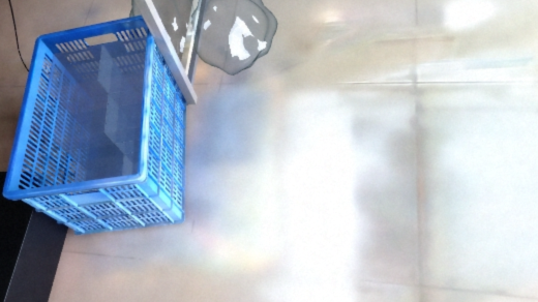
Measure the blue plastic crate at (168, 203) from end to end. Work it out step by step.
Physical size: about 77.6 cm
Opposite edges: (94, 24), (94, 232)
Size in the image = 232 - 24 = 208 px
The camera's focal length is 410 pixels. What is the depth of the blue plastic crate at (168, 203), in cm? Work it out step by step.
Depth = focal length * physical size / size in the image = 410 * 77.6 / 208 = 153.0 cm
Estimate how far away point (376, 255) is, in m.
1.351
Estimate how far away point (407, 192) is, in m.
1.414
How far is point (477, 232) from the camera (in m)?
1.317
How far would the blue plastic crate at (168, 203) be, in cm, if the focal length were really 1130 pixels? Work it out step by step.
Depth = focal length * physical size / size in the image = 1130 * 77.6 / 208 = 421.6 cm
